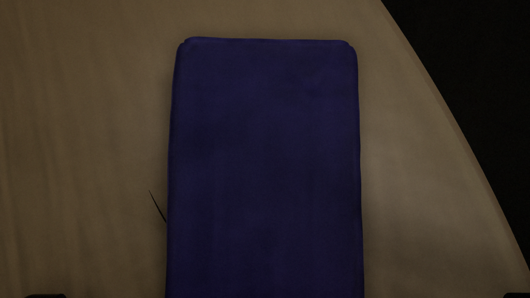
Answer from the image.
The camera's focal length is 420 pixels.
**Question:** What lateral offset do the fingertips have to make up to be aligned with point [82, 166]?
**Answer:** Estimate: 63 mm to the left.

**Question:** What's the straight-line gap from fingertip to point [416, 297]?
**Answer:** 56 mm.

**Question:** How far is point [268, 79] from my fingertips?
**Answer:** Around 51 mm to point [268, 79].

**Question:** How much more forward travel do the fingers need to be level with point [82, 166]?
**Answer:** About 44 mm, forward only.

